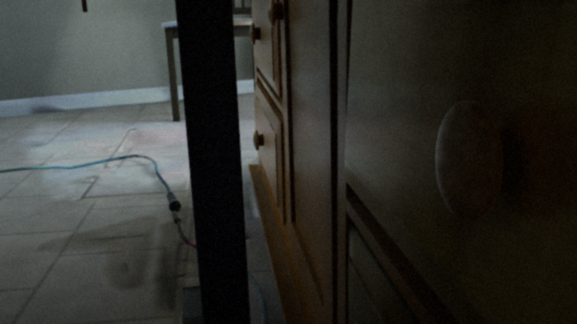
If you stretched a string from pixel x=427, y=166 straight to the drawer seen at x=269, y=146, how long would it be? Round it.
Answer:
Roughly 80 cm.
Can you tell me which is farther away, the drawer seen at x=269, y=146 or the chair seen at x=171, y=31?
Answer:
The chair is farther.
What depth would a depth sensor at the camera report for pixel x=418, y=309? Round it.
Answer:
Roughly 32 cm from the viewpoint.
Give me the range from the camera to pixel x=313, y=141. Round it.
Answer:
I'd say 66 cm.
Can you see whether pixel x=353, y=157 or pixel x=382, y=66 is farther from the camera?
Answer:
Looks like pixel x=353, y=157.
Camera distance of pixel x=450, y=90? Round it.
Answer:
Around 25 cm.
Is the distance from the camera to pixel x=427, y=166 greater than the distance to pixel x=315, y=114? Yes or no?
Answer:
No.
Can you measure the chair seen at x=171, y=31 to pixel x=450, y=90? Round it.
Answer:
~239 cm
